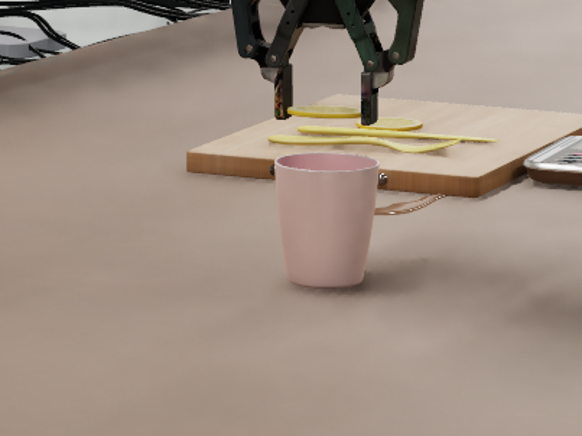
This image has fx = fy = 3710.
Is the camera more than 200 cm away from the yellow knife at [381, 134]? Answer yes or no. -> Yes
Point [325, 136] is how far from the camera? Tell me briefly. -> About 314 cm.
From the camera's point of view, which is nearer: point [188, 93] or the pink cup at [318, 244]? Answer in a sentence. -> That's the pink cup at [318, 244].
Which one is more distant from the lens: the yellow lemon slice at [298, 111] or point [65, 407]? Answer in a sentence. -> My answer is the yellow lemon slice at [298, 111].
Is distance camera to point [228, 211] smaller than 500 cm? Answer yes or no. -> Yes
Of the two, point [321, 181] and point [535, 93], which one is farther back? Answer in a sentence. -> I think point [535, 93].
